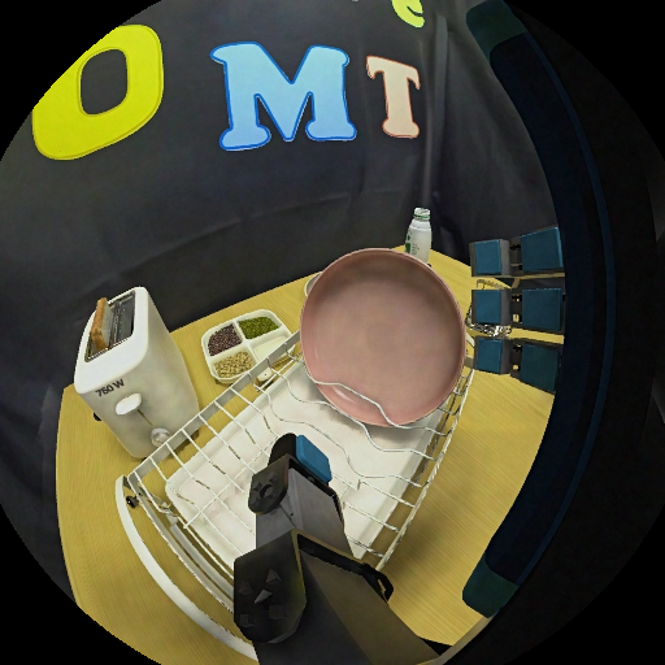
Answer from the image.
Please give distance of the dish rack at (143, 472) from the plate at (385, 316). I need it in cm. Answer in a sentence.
It's about 34.4 centimeters.
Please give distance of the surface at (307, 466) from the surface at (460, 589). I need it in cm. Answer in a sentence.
It's about 28.3 centimeters.
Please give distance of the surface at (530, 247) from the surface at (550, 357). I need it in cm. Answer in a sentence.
It's about 6.3 centimeters.
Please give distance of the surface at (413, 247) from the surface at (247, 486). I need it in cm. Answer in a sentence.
It's about 59.1 centimeters.
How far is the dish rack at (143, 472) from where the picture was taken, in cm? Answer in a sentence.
Its depth is about 20.7 centimeters.
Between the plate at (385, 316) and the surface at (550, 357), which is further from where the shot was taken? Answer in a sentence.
I think the plate at (385, 316).
